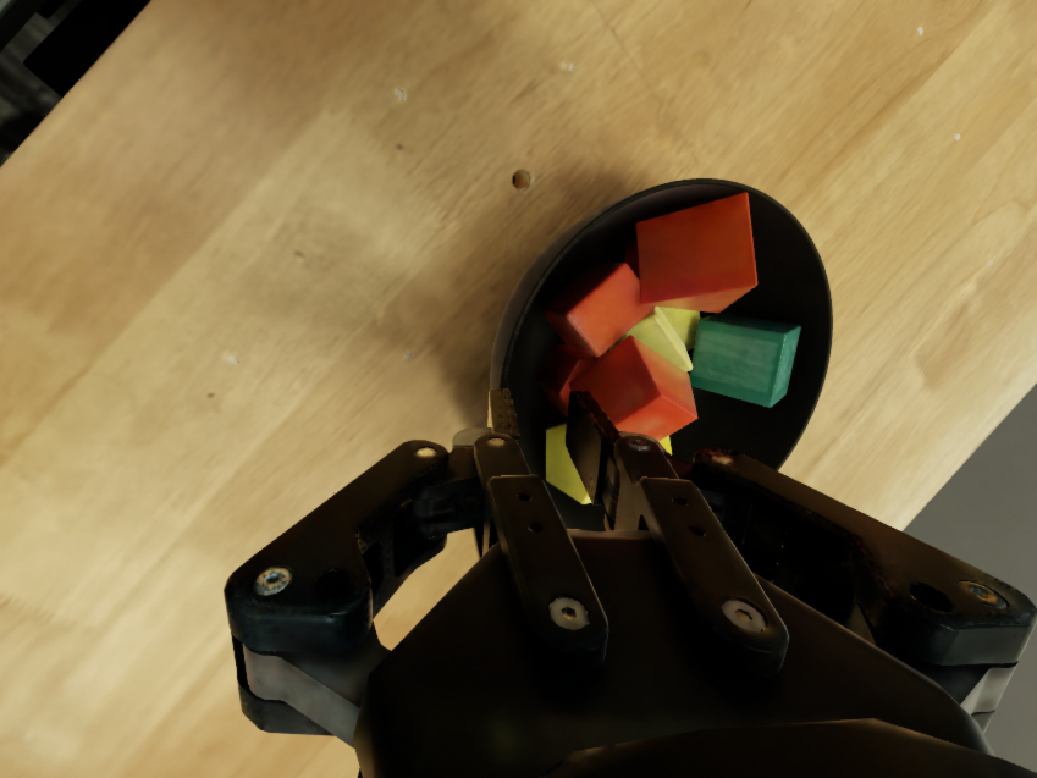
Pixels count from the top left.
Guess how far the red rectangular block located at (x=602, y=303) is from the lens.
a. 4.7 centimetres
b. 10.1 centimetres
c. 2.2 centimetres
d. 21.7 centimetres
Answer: d. 21.7 centimetres
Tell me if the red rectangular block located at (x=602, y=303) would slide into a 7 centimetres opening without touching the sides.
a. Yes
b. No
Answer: a. Yes
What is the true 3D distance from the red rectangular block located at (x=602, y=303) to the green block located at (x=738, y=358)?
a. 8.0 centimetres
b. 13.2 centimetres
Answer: a. 8.0 centimetres
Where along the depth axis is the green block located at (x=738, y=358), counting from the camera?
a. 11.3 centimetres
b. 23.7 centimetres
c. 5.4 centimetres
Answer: b. 23.7 centimetres
